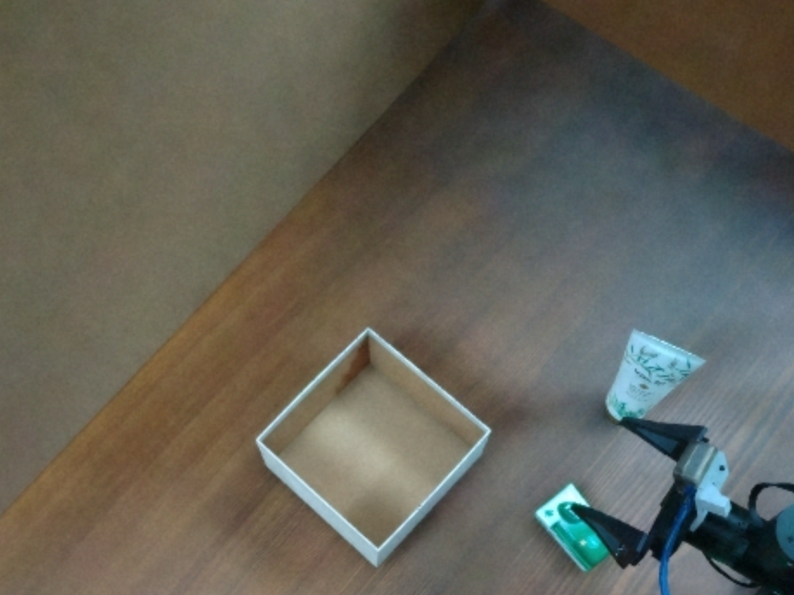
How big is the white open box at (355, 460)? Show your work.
Actual size ≈ 19.8 cm
Edge pixels: (312, 508), (430, 379)
Size in pixels = sqrt((430 - 312)^2 + (508 - 379)^2) = 175 px
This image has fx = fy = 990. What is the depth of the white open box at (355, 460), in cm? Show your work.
Depth = focal length * actual size / size in pixels = 990 * 19.8 / 175 = 112.0 cm
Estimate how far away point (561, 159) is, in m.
1.323
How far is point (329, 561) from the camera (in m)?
1.154
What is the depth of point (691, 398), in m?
1.205
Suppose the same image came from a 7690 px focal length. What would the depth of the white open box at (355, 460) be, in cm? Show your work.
Depth = focal length * actual size / size in pixels = 7690 * 19.8 / 175 = 870.1 cm
